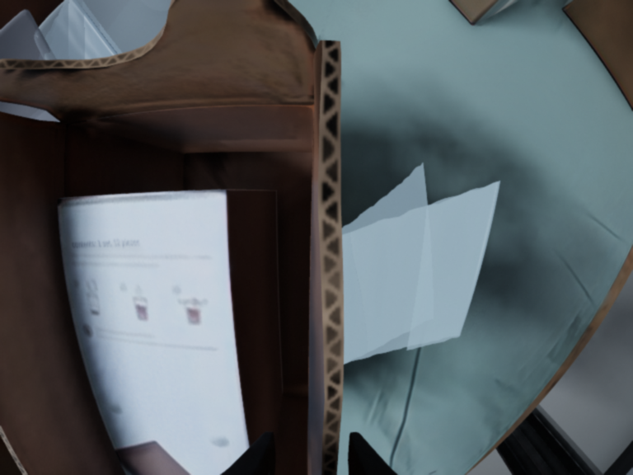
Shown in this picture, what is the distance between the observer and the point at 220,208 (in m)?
0.10

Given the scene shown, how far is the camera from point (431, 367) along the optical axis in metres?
0.27

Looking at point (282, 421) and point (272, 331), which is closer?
point (272, 331)

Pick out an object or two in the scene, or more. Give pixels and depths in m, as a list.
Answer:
- white folded sheet (391,250): 0.235 m

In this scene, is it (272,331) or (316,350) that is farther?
(272,331)

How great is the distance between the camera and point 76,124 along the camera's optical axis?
10.3 cm

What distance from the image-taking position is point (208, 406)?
0.11 metres

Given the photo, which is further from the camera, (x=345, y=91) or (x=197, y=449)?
(x=345, y=91)

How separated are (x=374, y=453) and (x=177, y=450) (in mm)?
89

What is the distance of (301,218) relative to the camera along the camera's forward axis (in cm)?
23.9

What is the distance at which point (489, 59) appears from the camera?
226 millimetres

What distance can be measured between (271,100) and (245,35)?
1.52 inches

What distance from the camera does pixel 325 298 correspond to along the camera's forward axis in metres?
0.05

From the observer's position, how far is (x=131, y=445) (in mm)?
113

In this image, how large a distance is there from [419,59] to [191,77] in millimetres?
212

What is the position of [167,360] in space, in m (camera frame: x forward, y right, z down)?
(0.106, -0.054, 0.045)

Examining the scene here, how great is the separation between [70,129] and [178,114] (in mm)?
50

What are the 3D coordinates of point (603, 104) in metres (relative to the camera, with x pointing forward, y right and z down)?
(0.227, 0.297, -0.138)
